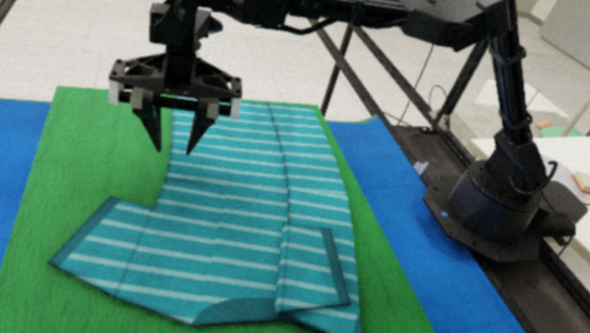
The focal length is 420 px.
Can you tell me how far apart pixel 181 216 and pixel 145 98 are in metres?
0.144

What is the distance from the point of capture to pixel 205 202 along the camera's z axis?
1.748ft

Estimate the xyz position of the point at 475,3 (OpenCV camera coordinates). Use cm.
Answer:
(20.0, -18.2, 47.4)

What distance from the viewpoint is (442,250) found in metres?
0.708

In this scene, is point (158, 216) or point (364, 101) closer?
point (158, 216)

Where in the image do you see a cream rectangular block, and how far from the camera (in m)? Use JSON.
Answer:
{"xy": [589, 185], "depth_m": 0.986}

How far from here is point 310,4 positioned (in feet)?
1.461

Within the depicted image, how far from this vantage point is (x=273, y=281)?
1.526 ft

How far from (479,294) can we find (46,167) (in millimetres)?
634

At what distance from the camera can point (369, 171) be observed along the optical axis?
2.755 feet

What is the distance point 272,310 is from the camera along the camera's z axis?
43.7 cm

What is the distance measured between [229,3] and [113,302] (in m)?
0.319

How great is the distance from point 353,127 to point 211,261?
57.2cm

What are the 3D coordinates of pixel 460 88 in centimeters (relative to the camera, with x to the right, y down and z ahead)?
(37.8, -17.7, 97.0)

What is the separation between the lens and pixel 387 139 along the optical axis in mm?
923

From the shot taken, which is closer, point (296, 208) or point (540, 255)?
point (296, 208)

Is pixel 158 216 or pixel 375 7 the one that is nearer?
pixel 375 7

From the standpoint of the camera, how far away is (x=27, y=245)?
1.417 ft
